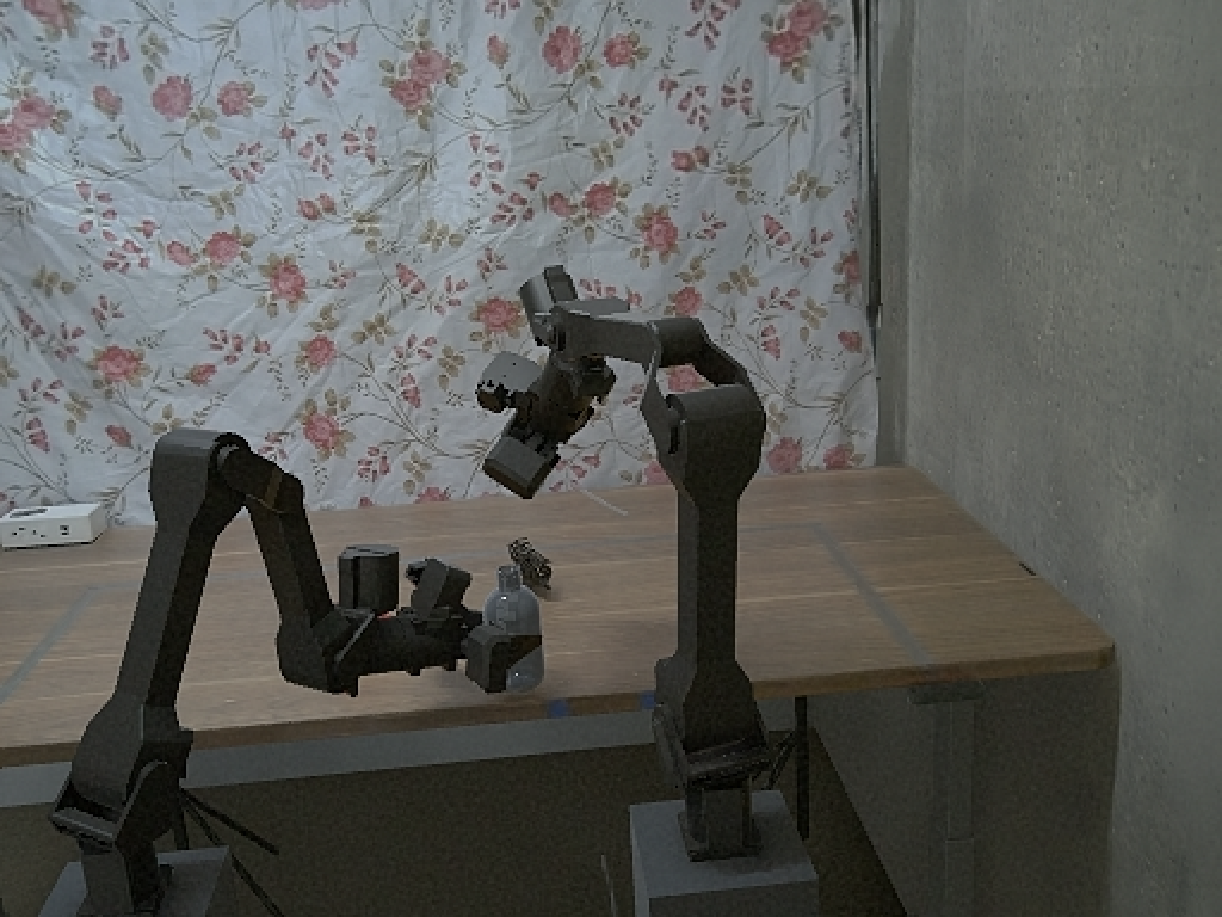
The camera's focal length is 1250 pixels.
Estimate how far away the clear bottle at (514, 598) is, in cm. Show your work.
Actual size ≈ 5.3 cm
Endpoints: (489, 596), (538, 600)
Size in the image = √((538 - 489)² + (600 - 596)²) = 49 px
Depth = focal length × actual size / size in the image = 1250 × 5.3 / 49 = 135.2 cm
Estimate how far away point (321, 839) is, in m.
2.680
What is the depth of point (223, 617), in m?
1.623
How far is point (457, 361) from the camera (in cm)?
201.4
